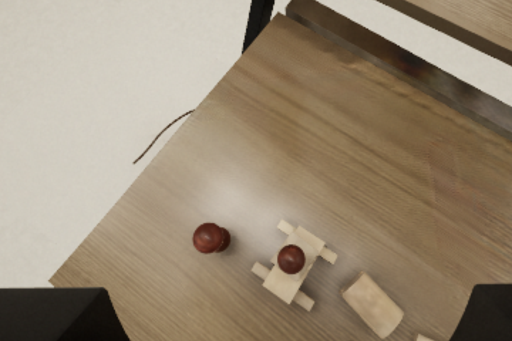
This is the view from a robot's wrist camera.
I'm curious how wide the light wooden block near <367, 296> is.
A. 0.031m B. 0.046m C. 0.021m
A. 0.031m
